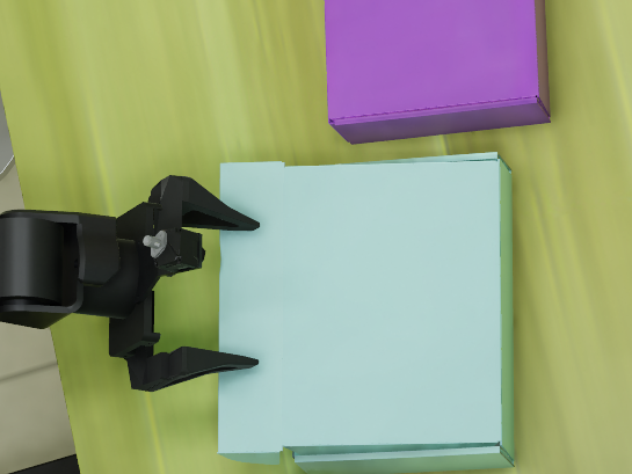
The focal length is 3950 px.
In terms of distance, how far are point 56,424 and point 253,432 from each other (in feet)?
3.115

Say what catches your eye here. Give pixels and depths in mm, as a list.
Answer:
- purple mailer box (426,11): 2929 mm
- light blue mailer box (394,285): 2865 mm

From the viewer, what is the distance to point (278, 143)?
2987mm

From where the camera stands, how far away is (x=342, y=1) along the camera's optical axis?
2949mm

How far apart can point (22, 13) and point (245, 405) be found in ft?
1.336

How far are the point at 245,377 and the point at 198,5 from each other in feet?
1.088

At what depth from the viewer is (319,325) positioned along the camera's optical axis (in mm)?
2864

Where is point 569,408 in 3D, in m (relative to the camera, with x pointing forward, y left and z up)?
(2.873, -0.185, -0.125)

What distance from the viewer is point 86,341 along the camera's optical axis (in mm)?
2986

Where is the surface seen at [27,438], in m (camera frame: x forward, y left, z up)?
(3.778, 0.277, -0.193)

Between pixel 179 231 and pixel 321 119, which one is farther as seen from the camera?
pixel 321 119

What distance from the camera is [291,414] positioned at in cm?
284.8

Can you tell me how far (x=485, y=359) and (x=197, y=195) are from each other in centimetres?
23.8

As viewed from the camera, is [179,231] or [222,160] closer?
[179,231]

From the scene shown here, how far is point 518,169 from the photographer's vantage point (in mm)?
2931

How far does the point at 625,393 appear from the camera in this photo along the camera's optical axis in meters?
2.865

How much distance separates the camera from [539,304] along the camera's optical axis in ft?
9.513
